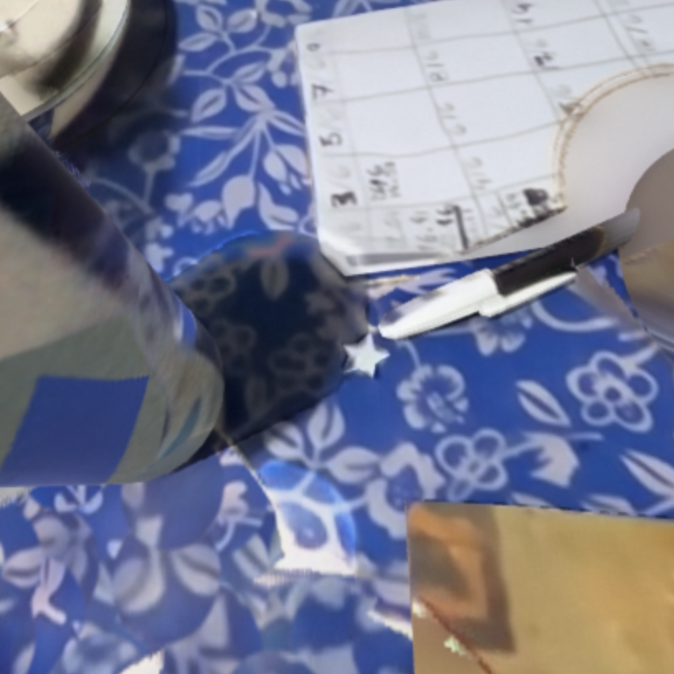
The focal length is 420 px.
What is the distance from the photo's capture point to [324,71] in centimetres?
16.1

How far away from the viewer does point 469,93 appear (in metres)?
0.155

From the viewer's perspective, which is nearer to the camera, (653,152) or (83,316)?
(83,316)

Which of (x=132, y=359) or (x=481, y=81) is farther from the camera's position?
(x=481, y=81)

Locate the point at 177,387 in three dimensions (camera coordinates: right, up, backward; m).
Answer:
(-0.036, -0.011, -0.090)

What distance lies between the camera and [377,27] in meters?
0.168

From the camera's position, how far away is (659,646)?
99 mm

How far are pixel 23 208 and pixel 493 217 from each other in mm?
127

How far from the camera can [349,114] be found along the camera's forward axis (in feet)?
0.507

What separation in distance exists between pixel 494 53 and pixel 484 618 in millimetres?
183

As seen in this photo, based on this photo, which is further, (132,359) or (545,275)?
(545,275)

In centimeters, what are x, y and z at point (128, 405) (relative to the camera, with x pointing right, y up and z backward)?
(-3.8, -1.3, -7.4)

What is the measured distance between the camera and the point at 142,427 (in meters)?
0.082

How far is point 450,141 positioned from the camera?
14.8cm

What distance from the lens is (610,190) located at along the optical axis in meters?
0.138

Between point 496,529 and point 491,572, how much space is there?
0.010 m

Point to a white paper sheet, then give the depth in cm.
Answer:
(623, 52), 15.8 cm
